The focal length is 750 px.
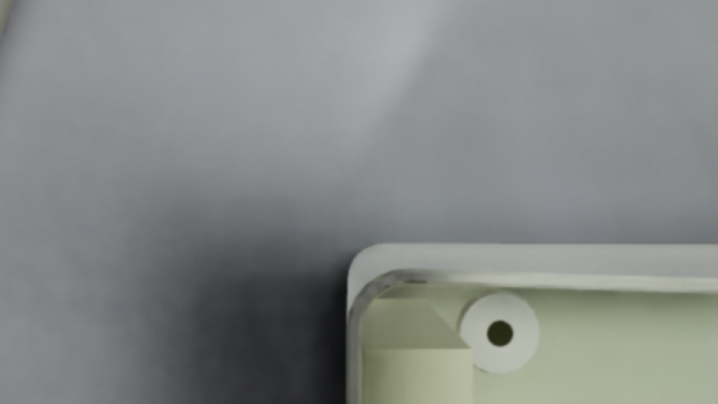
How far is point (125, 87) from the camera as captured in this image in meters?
0.14

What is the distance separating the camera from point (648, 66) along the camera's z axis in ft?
0.48

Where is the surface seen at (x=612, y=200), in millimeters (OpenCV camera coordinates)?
(49, 0, 145)

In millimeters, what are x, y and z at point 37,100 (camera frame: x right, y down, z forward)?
(-61, -19, 140)

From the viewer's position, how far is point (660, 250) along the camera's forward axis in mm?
119

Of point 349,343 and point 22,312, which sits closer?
point 349,343

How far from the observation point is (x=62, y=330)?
141mm

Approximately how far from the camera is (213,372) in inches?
5.62

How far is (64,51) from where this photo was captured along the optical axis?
14.0 centimetres

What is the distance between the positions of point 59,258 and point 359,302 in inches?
3.43

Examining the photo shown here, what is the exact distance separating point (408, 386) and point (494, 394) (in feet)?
0.16

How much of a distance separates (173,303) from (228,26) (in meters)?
0.05

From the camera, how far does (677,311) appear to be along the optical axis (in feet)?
0.45

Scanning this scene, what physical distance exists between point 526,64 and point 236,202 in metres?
0.06

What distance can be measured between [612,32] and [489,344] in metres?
0.07

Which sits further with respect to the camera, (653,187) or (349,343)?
(653,187)

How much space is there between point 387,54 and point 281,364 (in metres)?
0.06

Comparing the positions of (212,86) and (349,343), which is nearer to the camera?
(349,343)

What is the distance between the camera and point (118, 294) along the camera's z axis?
0.465 ft

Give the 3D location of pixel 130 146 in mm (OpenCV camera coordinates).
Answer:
(-43, -10, 141)

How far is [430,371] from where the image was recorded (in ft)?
0.30
